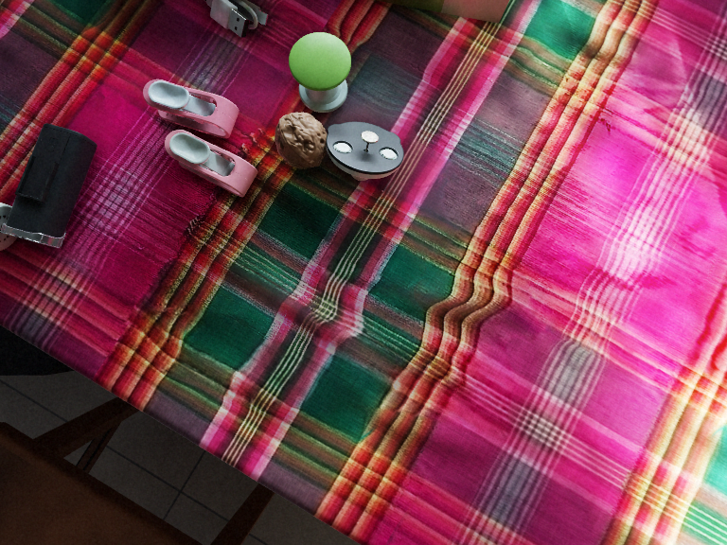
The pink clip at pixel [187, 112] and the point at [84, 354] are 154mm apart.
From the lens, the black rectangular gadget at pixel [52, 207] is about 233mm away.
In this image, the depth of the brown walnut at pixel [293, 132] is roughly 231mm.
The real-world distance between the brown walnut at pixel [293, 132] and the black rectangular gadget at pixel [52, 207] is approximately 142mm.
